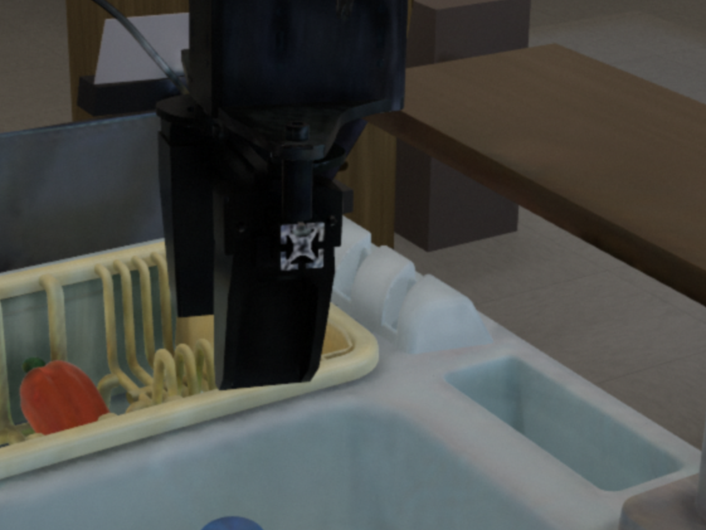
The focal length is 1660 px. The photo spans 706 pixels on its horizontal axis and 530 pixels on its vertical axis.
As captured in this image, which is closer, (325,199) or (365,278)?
(325,199)

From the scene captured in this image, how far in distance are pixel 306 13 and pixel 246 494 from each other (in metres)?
0.228

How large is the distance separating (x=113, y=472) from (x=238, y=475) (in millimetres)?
46

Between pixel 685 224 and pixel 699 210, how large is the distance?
1.9 centimetres

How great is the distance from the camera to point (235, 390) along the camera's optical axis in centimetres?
55.6

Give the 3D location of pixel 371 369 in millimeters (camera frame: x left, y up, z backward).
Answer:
(-7, -37, -586)

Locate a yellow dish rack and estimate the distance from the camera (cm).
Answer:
[155,416], 54.1 cm

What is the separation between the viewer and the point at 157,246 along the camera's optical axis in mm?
668

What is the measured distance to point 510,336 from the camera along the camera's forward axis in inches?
24.24

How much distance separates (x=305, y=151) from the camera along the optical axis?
0.347 m

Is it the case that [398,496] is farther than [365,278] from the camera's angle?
No

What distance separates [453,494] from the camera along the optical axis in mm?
544

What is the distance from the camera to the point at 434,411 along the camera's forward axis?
56.2 cm

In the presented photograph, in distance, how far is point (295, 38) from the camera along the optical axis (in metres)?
0.377

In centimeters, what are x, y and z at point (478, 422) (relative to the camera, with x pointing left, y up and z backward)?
(-4.2, -5.3, -55.6)

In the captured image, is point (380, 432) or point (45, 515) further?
point (380, 432)

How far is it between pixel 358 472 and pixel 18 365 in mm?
155

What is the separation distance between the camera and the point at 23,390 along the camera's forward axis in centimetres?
62.0
